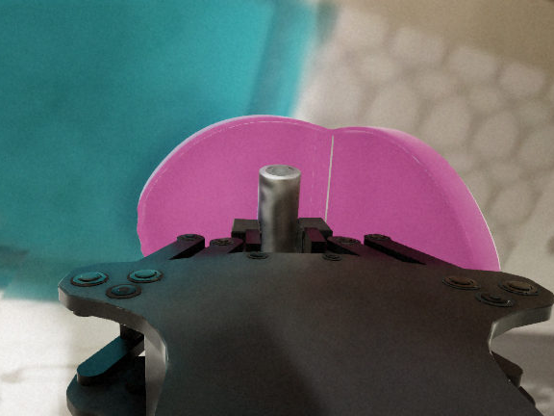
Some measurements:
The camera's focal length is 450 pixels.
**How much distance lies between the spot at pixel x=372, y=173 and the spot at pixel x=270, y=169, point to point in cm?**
3.8 cm.

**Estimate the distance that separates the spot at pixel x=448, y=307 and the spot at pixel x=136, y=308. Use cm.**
5.1 cm.

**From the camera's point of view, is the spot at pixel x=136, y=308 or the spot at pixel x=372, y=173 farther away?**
The spot at pixel x=372, y=173.

